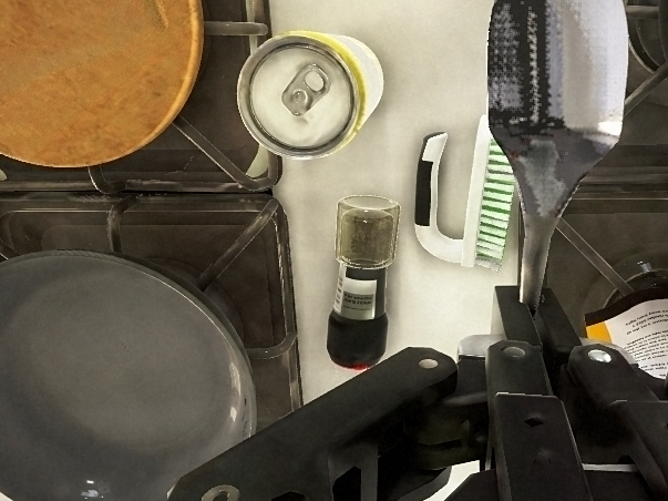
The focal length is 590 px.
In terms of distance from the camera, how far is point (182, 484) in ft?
0.28

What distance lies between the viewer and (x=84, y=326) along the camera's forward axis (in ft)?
1.43

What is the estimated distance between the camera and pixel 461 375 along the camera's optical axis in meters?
0.12

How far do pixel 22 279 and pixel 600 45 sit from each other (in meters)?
0.39

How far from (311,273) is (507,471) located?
14.49 inches

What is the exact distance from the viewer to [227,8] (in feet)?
1.34

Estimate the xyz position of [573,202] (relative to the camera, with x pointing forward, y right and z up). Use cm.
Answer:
(41.0, 17.7, 3.5)

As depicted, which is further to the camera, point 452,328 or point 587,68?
point 452,328

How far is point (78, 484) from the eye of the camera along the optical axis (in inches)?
18.05

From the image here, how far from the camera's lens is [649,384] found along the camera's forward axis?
11.4 centimetres

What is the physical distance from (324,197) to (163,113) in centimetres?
11.8

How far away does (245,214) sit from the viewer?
0.45 m

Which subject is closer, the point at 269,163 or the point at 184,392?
the point at 269,163

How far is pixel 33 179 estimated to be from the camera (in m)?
0.45

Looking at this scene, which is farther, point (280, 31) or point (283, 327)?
point (283, 327)

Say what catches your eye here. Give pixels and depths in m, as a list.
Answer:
- dark frying pan (85,406): 0.458 m
- brown round wooden board (95,32): 0.358 m
- metal spoon (553,36): 0.124 m
- pepper grinder (348,329): 0.408 m

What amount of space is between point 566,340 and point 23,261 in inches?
13.43

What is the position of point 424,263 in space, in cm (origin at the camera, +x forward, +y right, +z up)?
(42.9, 6.8, -0.9)
